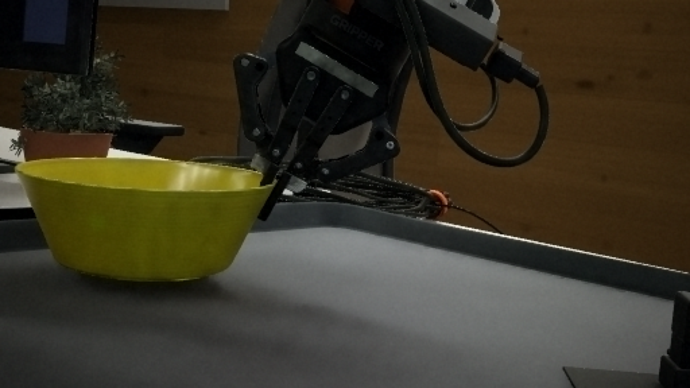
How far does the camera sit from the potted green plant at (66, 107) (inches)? 41.9 in
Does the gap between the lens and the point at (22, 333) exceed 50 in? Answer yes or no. no
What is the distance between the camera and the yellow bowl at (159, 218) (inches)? 26.9 in
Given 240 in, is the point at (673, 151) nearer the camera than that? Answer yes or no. yes
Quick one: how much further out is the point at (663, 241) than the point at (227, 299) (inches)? 69.6 in
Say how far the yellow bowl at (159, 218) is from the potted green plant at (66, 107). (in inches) 16.6 in
